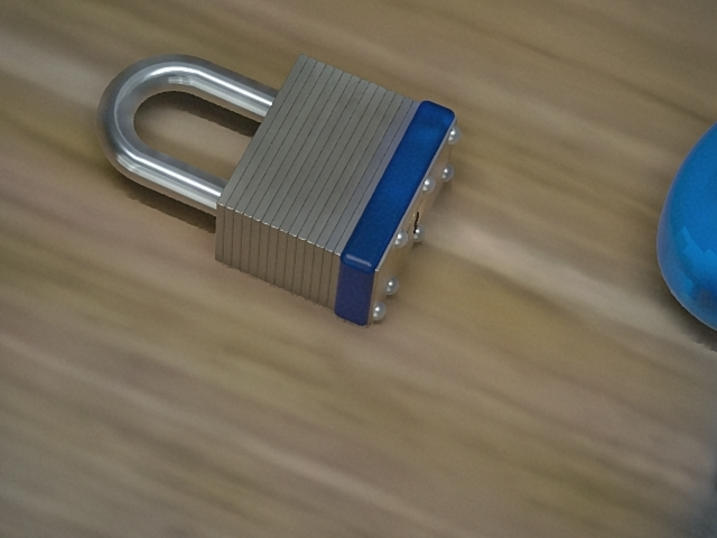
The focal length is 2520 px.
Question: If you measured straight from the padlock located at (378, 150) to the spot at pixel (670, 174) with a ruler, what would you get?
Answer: 72 millimeters

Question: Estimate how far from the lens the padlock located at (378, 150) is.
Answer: 524 millimeters

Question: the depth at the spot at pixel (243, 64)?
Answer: 562 millimeters

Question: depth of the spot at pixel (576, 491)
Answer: 515 millimeters

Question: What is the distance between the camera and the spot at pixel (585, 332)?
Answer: 534 millimeters

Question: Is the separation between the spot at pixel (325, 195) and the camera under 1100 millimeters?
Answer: yes

